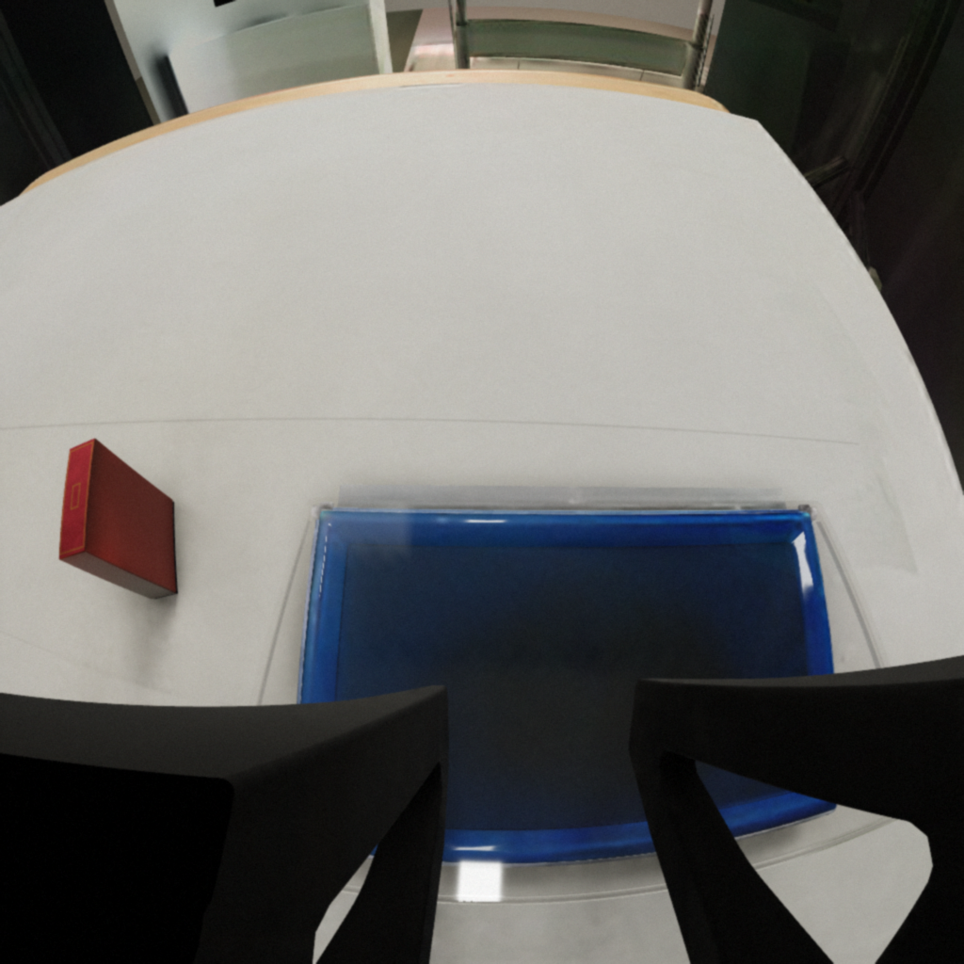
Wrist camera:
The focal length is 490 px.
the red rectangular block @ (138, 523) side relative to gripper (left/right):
Left
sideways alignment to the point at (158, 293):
0.163 m to the left
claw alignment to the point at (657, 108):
0.115 m to the right / 0.301 m up
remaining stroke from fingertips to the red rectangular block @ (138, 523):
0.041 m
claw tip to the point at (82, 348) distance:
0.247 m
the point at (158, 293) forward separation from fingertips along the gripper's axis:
0.113 m
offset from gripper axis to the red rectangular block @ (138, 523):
0.106 m to the left / 0.027 m up
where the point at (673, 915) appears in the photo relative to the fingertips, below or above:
Below
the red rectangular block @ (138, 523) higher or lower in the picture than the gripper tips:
Higher
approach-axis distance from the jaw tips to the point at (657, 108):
0.192 m
